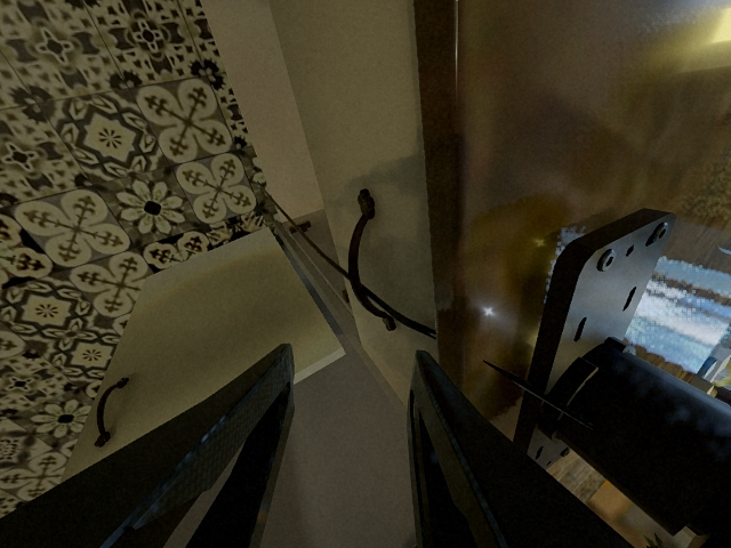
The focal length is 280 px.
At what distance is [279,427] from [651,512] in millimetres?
163

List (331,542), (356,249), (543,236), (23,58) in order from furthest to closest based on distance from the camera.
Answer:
(23,58)
(331,542)
(356,249)
(543,236)

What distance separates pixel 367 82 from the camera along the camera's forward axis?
0.146m

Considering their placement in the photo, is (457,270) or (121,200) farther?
(121,200)

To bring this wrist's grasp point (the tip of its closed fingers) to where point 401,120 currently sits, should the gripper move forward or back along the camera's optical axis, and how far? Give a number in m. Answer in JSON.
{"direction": "forward", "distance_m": 0.039}

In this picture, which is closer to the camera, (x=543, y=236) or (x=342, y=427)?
(x=543, y=236)

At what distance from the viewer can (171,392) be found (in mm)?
442

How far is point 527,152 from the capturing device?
0.111 meters

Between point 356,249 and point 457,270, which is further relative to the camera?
point 356,249

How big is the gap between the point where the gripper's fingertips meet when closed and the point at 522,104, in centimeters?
10.9

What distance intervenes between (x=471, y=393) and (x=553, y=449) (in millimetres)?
91

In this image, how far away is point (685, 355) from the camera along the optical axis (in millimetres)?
455

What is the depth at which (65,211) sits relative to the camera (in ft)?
2.596

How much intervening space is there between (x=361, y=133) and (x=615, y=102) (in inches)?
4.82

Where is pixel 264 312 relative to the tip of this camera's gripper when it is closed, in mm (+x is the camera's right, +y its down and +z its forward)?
(-195, 46, 462)

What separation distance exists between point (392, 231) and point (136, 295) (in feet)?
3.634

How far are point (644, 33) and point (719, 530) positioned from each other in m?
0.197

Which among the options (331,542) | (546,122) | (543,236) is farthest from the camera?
(331,542)

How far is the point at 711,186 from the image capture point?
21.1cm

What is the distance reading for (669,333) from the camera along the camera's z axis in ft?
1.131

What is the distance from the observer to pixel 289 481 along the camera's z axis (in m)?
0.496

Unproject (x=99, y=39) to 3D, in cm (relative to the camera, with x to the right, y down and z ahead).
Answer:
(-65.3, -57.7, 69.2)

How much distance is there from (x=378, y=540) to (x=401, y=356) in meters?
0.256

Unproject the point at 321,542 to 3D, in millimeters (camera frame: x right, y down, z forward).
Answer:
(-62, 382, 400)

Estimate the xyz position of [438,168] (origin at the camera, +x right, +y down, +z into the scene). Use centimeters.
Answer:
(2.8, -4.1, 10.8)

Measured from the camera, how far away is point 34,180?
0.741m

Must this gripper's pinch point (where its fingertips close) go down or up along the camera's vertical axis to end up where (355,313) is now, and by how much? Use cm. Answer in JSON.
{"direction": "down", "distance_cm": 2.4}
